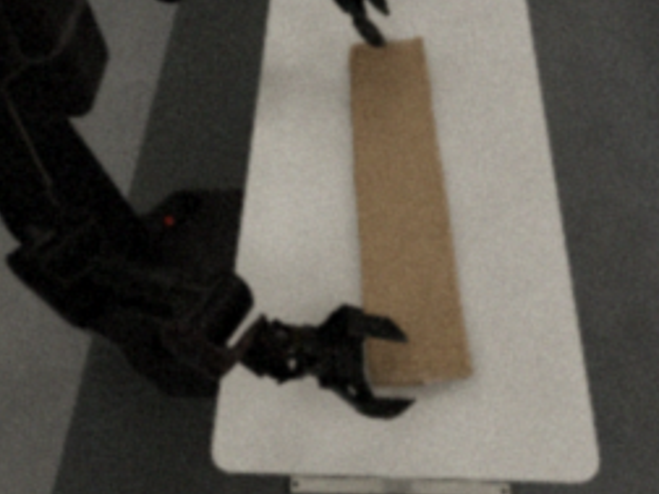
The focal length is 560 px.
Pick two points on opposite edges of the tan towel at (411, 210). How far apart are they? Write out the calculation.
Physical span ≈ 16.8 cm
Endpoints: (358, 218), (447, 205)
Span in pixels = √((447 - 358)² + (218 - 205)²) = 90 px
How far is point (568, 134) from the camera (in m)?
2.08
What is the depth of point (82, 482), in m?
1.72
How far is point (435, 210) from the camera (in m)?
1.05
